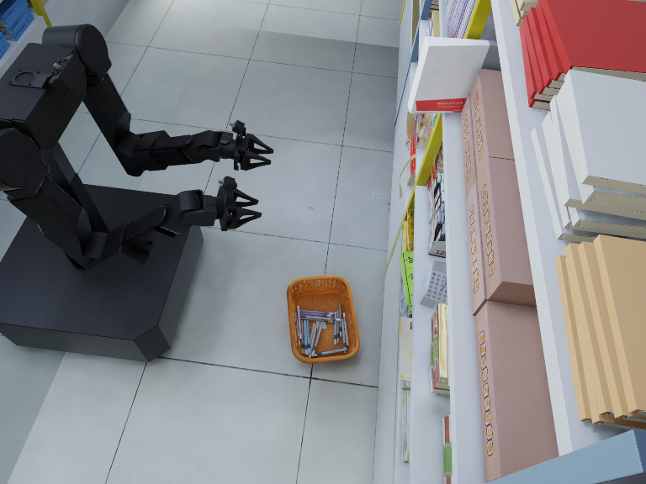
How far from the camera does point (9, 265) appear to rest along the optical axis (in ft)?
5.369

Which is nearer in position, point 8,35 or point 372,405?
point 372,405

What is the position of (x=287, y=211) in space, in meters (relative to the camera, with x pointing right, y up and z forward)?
(-0.162, 0.140, 2.136)

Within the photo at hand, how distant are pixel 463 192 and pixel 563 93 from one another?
459 mm

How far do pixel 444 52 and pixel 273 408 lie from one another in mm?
1257

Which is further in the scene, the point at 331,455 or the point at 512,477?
the point at 331,455

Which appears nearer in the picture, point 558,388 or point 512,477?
point 558,388

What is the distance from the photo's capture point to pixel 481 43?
40.81 inches

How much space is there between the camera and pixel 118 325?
1538 millimetres

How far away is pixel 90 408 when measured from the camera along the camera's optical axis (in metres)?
1.614

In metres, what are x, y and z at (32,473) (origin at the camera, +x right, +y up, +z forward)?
(-0.925, -0.737, 1.496)

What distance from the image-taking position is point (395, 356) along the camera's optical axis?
4.676 feet

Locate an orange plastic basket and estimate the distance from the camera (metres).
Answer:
(296, 350), 1.684 metres

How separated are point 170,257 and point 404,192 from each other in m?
0.893

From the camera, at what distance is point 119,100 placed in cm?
133.7

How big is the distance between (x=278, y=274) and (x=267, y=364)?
0.384 m

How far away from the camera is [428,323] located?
1.216m

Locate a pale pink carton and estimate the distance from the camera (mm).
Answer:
[468, 128], 1093 mm

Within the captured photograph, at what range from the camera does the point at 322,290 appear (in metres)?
1.903
